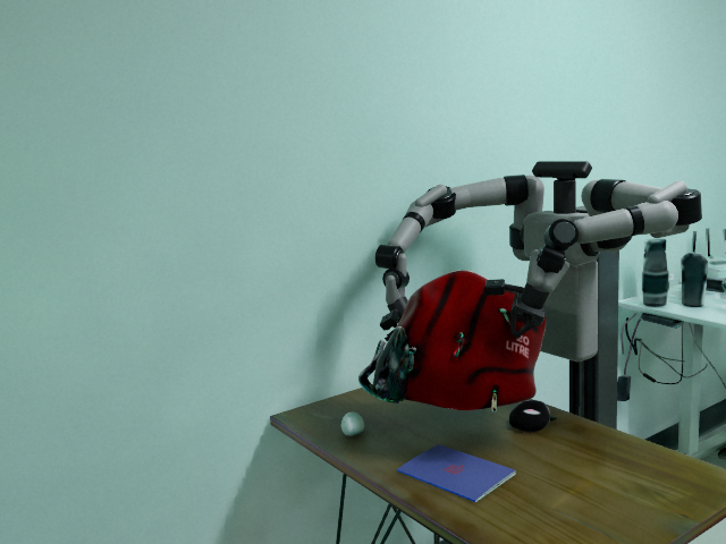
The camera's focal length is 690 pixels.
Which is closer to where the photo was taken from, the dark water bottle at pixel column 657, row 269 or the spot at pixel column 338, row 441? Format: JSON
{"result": "spot at pixel column 338, row 441"}

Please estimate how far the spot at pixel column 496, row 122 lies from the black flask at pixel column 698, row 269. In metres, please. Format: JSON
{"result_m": 0.96}

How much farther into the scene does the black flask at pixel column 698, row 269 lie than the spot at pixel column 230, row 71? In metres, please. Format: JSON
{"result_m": 0.81}

